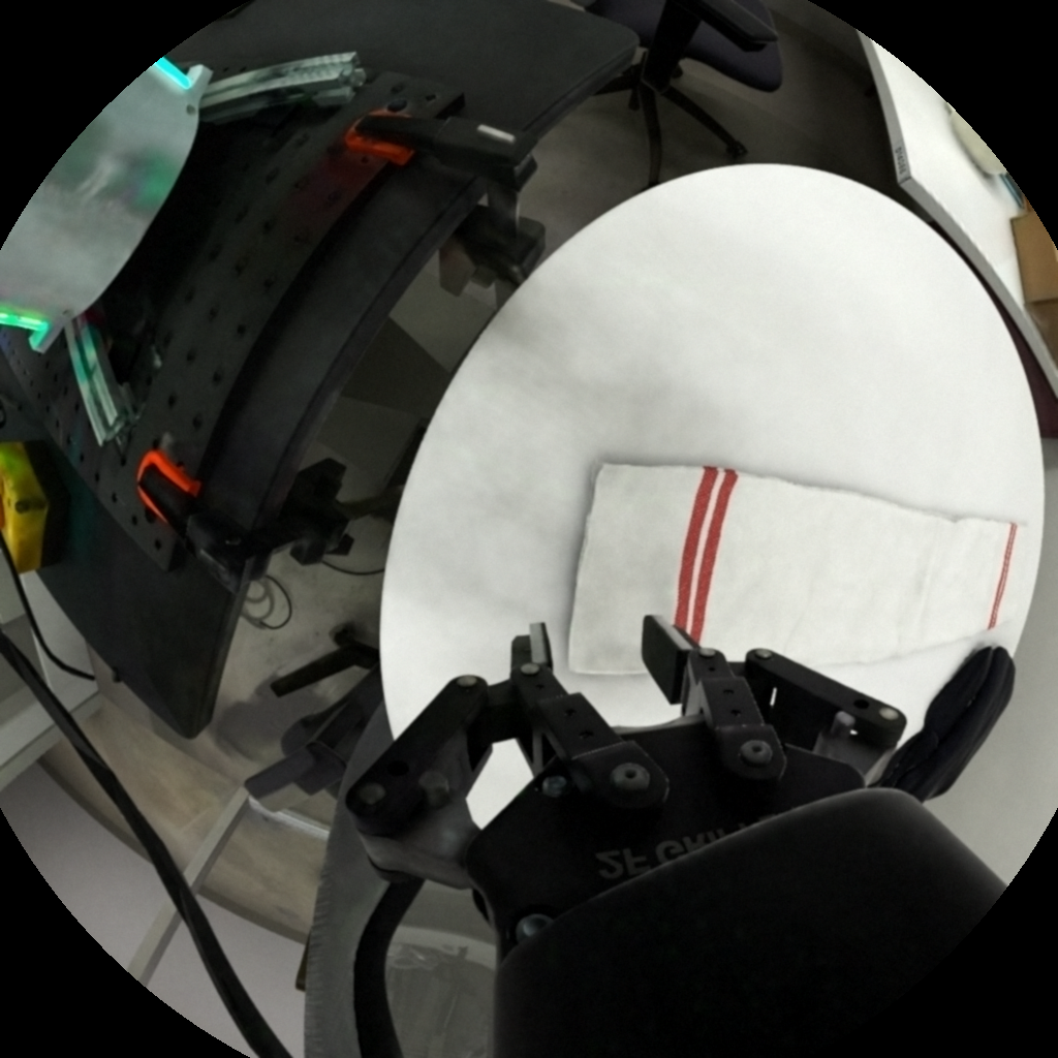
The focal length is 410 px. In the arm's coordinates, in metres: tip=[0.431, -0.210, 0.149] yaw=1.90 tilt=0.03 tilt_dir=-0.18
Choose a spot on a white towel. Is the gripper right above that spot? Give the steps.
White towel: at (757, 562)
Where the gripper would land: (569, 574)
Gap right in the image ≈ 0.127 m
Gap up in the image ≈ 0.003 m
Image right, in the arm's axes = (cos(yaw), sin(yaw)) = (cos(1.90), sin(1.90)) = (-0.323, 0.946)
Image up, in the arm's axes = (-sin(yaw), cos(yaw)) = (-0.946, -0.323)
Move = gap right × image right + gap up × image up = 0.127 × (-0.323, 0.946) + 0.003 × (-0.946, -0.323) = (-0.044, 0.119) m
Target = tip + move = (0.431, -0.210) + (-0.044, 0.119) = (0.387, -0.091) m
Distance to move = √((-0.044)² + 0.119²) = 0.127 m
Lined up (within 0.02 m)? 0.127 ≥ 0.02, so no
